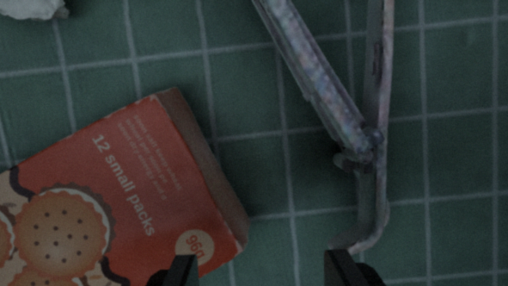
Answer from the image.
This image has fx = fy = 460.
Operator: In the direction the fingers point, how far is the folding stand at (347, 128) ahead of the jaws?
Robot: Approximately 52 millimetres.
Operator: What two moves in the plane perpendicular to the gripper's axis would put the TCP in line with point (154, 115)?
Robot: 46 millimetres left, 51 millimetres up.
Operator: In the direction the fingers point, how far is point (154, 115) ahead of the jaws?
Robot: Approximately 61 millimetres.
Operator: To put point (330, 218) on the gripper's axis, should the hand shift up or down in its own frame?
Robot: Down.
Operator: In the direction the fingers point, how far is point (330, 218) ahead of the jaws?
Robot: Approximately 112 millimetres.
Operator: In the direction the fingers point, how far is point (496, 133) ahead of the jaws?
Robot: Approximately 111 millimetres.
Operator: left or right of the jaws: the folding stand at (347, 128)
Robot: Right.
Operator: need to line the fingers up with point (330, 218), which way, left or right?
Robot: Right.
